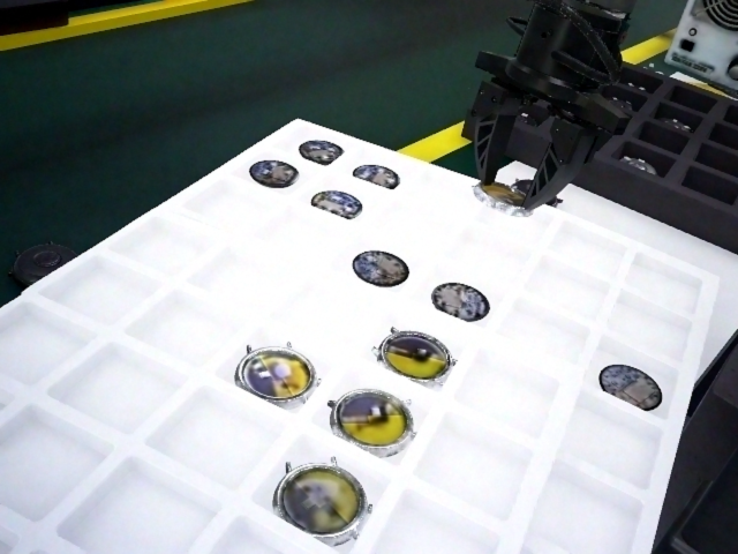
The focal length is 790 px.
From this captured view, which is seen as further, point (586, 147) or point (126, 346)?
point (586, 147)

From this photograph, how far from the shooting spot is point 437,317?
60.1 centimetres

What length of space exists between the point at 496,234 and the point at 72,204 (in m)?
0.397

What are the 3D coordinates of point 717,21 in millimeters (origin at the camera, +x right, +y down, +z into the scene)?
(542, -397, 1227)

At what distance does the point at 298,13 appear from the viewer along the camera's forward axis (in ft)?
3.961

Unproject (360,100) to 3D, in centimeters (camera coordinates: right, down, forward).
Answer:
(-1.1, -22.3, 100.3)

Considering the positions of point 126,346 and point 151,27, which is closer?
point 126,346

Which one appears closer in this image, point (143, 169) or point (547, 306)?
point (547, 306)

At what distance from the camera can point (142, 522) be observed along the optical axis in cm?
43.2

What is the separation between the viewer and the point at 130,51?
3.308 feet

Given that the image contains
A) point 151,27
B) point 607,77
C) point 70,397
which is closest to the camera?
point 70,397

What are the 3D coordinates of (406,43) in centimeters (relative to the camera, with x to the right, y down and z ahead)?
(5.6, -35.0, 118.3)

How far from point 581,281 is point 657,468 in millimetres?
219

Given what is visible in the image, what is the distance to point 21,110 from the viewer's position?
0.851 meters

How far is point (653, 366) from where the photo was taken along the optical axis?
25.57 inches

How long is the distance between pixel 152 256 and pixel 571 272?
14.69 inches

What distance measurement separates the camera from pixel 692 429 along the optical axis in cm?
133.6

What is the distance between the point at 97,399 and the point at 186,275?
130mm

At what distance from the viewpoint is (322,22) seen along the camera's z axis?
119.3 cm

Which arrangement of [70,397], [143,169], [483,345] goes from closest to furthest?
[70,397], [483,345], [143,169]

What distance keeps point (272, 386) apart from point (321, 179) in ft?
1.010

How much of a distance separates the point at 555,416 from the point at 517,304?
0.154 metres

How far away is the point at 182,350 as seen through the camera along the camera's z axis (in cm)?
55.2
